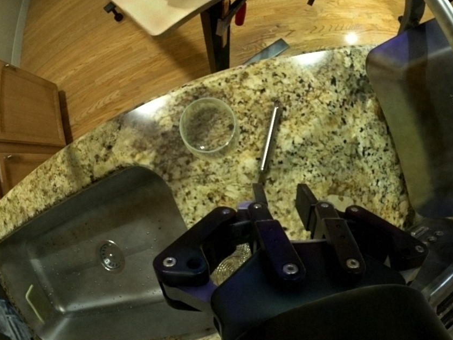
hand-frame displacement to the clear drinking glass seen at x=217, y=131	left 71 millimeters; up 21 millimeters; forward 201 millimeters
the metal wire skimmer spoon seen at x=271, y=127 ahead of fingertips along the tool axis	198 millimeters
sideways offset of point x=229, y=85 from fingertips	left 52 millimeters
TCP lateral offset to point x=401, y=144	right 204 millimeters
